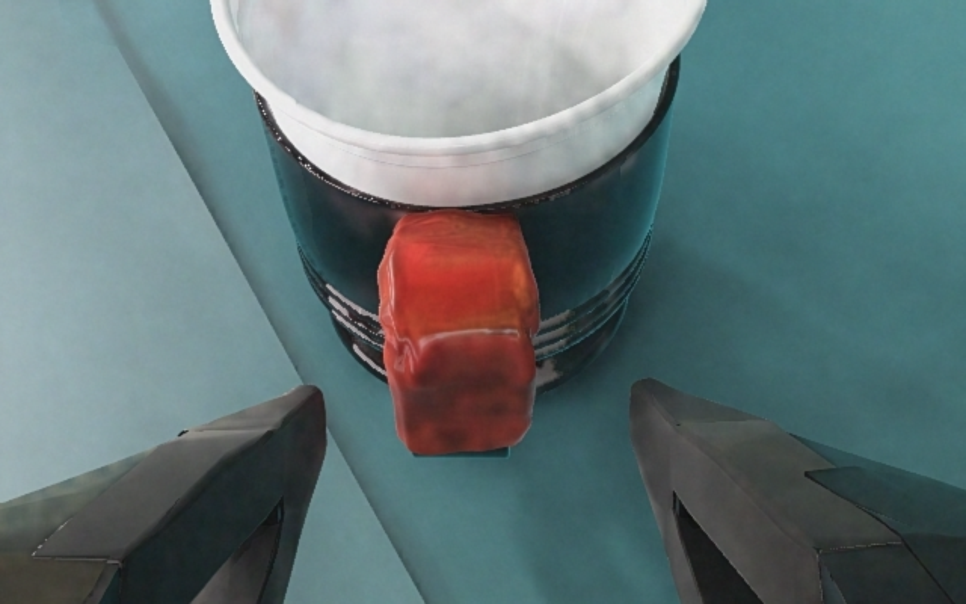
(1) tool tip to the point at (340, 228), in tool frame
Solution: left 23 mm; up 19 mm; forward 28 mm
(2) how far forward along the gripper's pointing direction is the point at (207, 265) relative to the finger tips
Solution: 83 mm
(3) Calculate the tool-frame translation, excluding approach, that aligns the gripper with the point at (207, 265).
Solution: left 61 mm; down 15 mm
